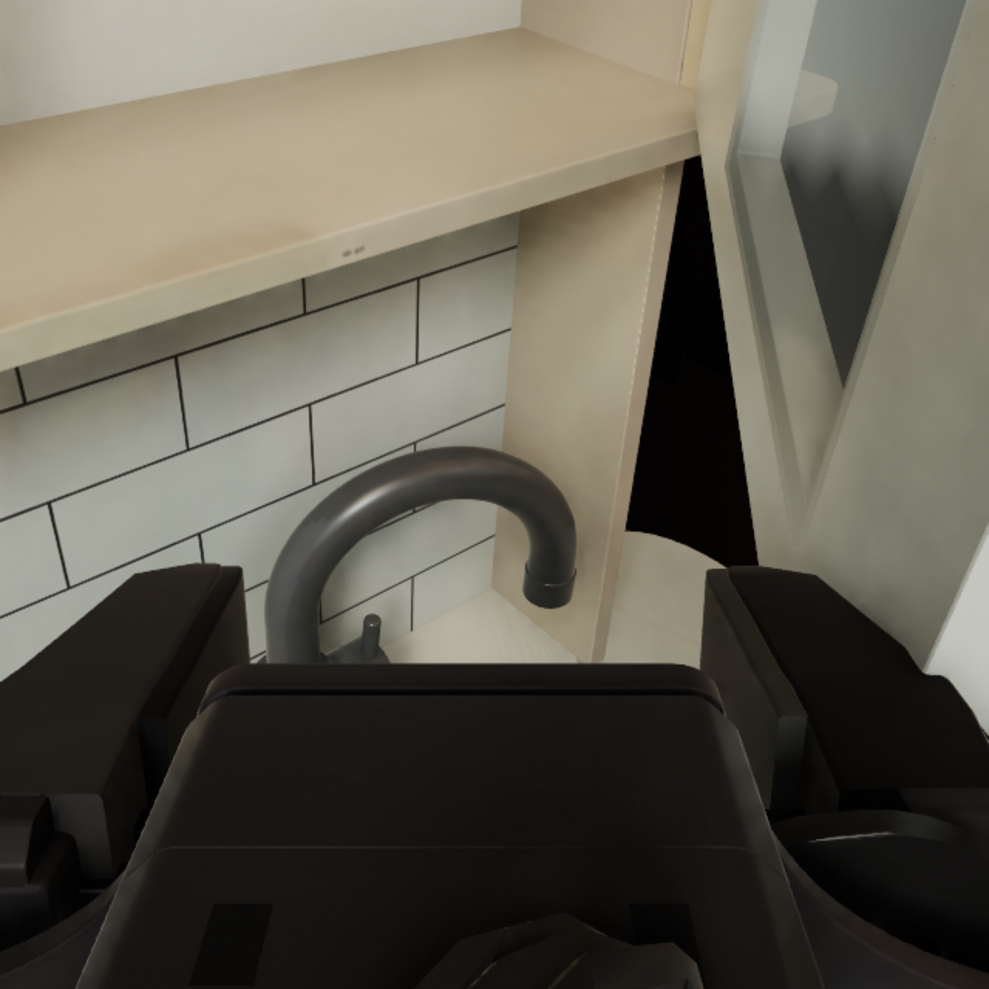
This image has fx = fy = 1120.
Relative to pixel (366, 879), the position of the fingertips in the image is higher.
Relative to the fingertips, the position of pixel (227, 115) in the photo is higher.
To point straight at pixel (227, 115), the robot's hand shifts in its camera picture up.
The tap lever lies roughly 0.320 meters from the fingertips.
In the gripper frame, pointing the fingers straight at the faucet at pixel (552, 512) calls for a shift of 0.024 meters right and 0.108 meters down.
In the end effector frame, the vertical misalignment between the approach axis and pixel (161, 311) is 0.009 meters up.
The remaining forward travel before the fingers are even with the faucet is 0.273 meters.
